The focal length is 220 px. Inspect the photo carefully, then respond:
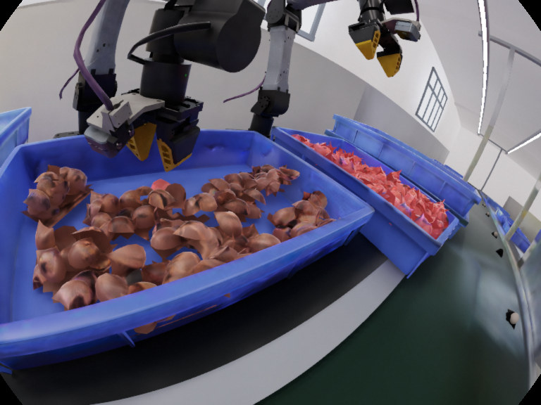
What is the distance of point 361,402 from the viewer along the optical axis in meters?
0.136

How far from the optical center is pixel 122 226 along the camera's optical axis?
0.179 m

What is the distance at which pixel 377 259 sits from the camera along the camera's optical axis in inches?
11.81

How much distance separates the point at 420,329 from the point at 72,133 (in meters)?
0.751

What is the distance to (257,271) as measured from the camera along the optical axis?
14.1 centimetres

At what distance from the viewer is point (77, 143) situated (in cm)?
21.5

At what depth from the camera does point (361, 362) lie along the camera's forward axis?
17.7cm

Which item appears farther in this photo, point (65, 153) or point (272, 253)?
point (65, 153)

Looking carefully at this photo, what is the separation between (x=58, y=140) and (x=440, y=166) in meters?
1.117

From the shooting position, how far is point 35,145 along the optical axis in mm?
167

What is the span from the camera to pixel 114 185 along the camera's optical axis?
0.264 meters

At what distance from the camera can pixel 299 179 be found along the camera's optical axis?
350mm

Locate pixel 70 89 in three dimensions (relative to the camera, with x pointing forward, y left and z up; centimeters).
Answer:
(85.9, 127.3, 72.1)

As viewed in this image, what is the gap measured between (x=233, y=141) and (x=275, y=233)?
213 mm

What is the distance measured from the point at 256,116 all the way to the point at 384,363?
0.613m

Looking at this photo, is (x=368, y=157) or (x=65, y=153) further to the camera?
(x=368, y=157)

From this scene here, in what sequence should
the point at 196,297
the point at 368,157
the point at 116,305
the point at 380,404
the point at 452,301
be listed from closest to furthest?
the point at 116,305 < the point at 196,297 < the point at 380,404 < the point at 452,301 < the point at 368,157

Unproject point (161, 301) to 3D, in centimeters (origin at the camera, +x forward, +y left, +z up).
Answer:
(9.8, 5.7, -5.2)

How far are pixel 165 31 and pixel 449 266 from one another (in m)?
0.634

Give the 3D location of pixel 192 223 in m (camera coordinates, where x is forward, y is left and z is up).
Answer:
(0.190, 0.070, -0.019)

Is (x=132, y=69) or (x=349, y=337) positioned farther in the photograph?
(x=132, y=69)

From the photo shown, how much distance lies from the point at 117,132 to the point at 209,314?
0.581ft

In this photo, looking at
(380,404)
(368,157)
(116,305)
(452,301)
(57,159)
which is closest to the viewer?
(116,305)
